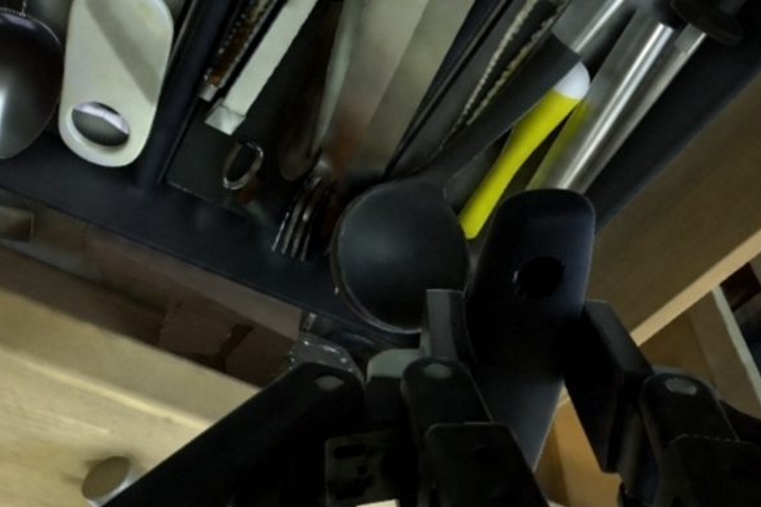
(1) How far does the hand need to go straight ahead to be even with the sharpening steel at 718,9? Reply in plain English.
Solution: Looks like 191 millimetres.
(2) How far does the hand need to go straight ahead to be even with the black ladle at 392,220? Reply in plain English.
Solution: Looks like 252 millimetres.
(3) How far does the hand need to go straight ahead to be even with the long narrow utensil at 544,12? Reply in plain English.
Solution: Looks like 217 millimetres.
(4) Estimate the sideways and vertical offset of the sharpening steel at 718,9 from the gripper's line of sight. Reply in plain English.
Solution: The offset is 114 millimetres to the right and 66 millimetres up.
